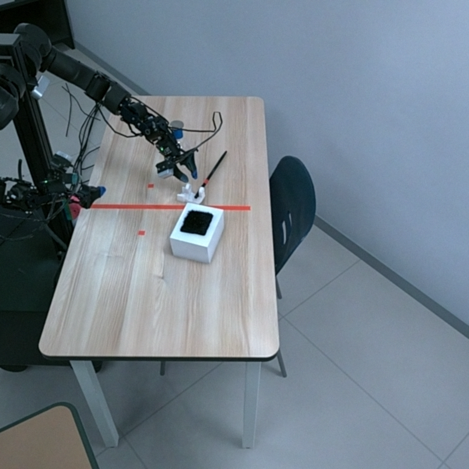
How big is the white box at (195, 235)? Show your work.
Physical size ≈ 16.7 cm
Opposite edges: (190, 259), (203, 205)
Size in the image = √((203 − 190)² + (259 − 205)²) = 56 px
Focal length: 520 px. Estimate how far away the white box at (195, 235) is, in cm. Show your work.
Depth = focal length × physical size / size in the image = 520 × 16.7 / 56 = 155.1 cm
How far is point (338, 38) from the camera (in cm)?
195.5
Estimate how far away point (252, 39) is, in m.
2.336
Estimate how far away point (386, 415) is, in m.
1.924
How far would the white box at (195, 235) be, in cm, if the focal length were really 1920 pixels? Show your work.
Depth = focal length × physical size / size in the image = 1920 × 16.7 / 56 = 572.6 cm
